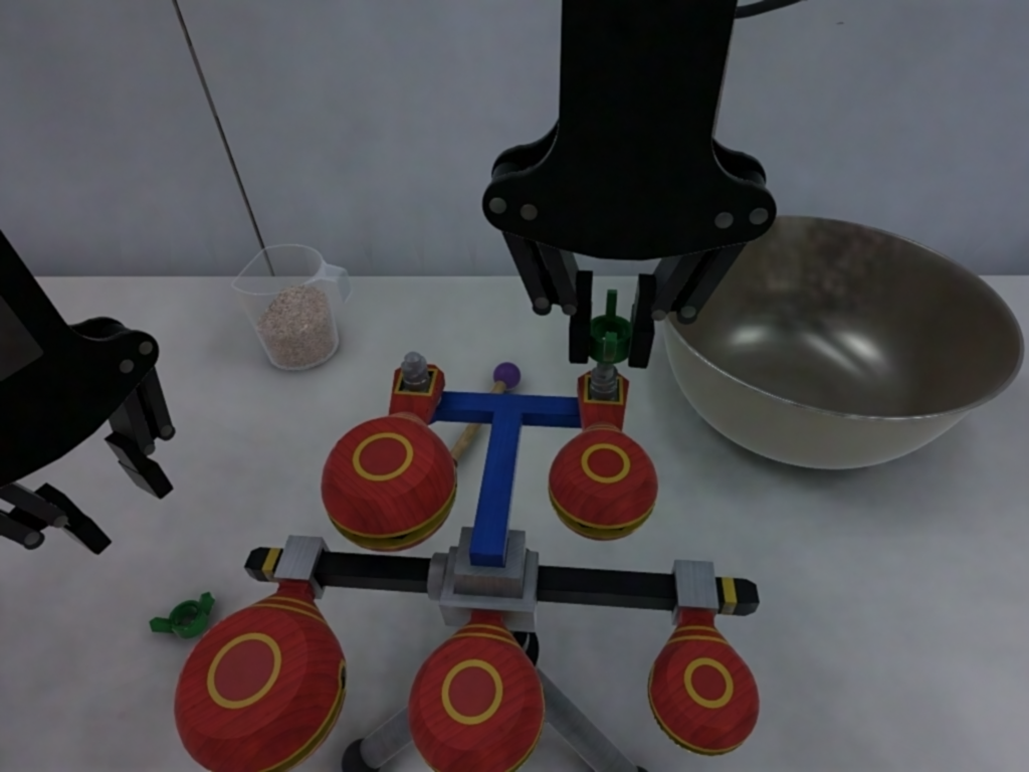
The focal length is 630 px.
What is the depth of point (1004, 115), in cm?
49.7
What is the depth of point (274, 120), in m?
0.522
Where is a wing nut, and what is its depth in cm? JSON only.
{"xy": [195, 626], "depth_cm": 34.9}
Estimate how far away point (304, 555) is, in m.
0.243
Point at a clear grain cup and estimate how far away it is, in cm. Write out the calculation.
Pixel: (298, 326)
Edge pixels: (272, 246), (329, 356)
Size in pixels = sqrt((329 - 272)^2 + (356 - 246)^2) = 124 px
Physical size ≈ 9.9 cm
Distance from the camera = focal length * physical size / size in pixels = 630 * 9.9 / 124 = 50.3 cm
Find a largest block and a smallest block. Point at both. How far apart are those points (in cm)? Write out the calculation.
Largest block: at (264, 704), depth ≈ 19.8 cm
Smallest block: at (695, 655), depth ≈ 20.7 cm
Difference in the image plane ≈ 13.9 cm
Depth difference = 20.7 - 19.8 = 0.9 cm
Distance = sqrt(difference in the image plane^2 + depth difference^2) = sqrt(13.9^2 + 0.9^2) = 13.9 cm
